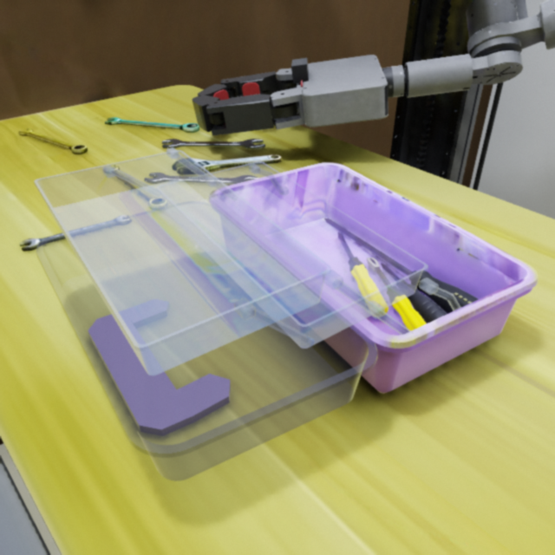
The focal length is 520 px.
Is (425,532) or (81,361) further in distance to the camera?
(81,361)

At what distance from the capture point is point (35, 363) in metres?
0.418

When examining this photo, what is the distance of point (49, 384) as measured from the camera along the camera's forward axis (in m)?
0.399

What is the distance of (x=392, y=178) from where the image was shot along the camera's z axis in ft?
2.316

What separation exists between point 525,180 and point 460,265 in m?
1.842

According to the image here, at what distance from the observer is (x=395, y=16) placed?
1.484 metres

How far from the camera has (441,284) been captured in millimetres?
459

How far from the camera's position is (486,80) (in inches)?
29.28

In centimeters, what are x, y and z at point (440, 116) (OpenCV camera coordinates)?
(31.3, -31.0, 99.2)

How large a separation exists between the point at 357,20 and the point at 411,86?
78.9 cm

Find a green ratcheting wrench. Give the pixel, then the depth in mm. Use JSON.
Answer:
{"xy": [188, 129], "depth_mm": 849}

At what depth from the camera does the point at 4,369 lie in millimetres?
413

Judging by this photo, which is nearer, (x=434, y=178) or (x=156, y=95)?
(x=434, y=178)

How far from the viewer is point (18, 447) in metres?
0.353

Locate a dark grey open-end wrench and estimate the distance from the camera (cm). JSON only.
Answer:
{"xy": [251, 142], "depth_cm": 80.6}

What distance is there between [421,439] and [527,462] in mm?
69

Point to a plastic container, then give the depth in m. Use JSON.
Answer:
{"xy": [207, 316], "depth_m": 0.312}

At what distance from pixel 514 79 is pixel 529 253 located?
1686 mm

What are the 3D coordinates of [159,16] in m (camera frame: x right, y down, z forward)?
(-0.236, -0.525, 1.035)

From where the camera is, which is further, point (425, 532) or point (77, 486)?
point (77, 486)

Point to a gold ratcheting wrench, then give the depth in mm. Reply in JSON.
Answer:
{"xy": [76, 148], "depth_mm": 777}
